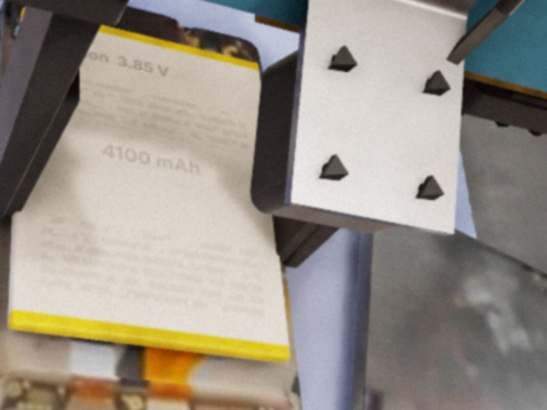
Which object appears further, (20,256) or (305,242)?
(305,242)

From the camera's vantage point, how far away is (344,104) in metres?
0.159

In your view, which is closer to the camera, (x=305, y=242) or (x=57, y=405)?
(x=57, y=405)

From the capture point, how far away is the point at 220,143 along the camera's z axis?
0.264 metres

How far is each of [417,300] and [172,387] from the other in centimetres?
6.9

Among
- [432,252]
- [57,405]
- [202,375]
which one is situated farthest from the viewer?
[432,252]

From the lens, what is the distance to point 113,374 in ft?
0.747

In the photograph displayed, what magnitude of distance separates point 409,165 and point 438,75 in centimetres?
1.4

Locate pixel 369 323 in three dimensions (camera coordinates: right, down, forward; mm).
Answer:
(22, 27, 258)

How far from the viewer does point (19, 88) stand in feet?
0.672

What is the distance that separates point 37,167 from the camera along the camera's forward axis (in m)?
0.217

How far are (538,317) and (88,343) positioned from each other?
11.9 cm

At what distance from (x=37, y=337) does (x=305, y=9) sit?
0.328ft

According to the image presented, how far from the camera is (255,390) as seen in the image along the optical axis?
0.241 m

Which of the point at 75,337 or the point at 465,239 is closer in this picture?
the point at 75,337

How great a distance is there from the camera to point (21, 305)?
0.218m

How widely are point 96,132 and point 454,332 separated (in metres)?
0.097

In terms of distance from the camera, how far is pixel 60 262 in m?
0.227

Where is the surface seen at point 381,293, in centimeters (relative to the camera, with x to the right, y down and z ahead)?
(2.5, 2.1, 26.4)

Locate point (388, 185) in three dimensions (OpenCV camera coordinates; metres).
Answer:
(0.016, -0.003, 0.160)

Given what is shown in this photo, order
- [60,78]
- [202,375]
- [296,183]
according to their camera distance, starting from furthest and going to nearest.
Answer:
[202,375] > [60,78] > [296,183]

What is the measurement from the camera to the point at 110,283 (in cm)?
22.9
